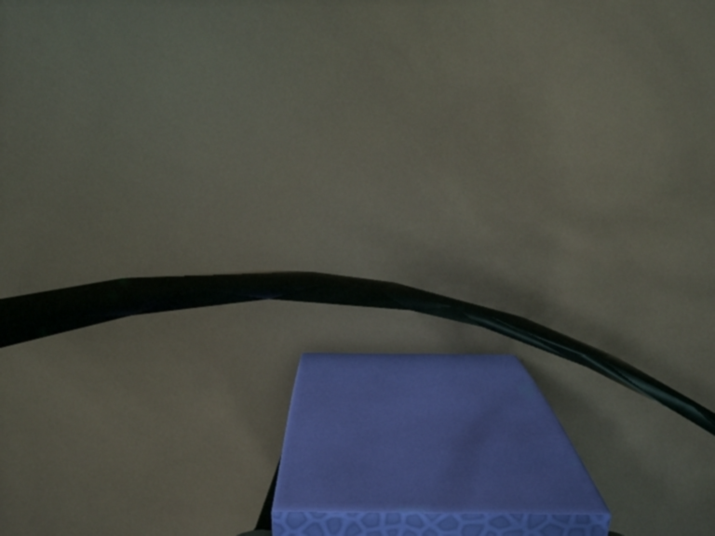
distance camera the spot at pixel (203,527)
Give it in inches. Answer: ~6.5 in.
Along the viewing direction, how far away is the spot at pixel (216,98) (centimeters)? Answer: ~12.5 cm.
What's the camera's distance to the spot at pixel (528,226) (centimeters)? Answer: ~13.4 cm.
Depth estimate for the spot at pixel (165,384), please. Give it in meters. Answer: ~0.149 m.
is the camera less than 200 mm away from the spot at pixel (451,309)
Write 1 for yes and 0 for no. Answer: 1
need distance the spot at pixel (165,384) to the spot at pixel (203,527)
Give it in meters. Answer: ~0.051 m.
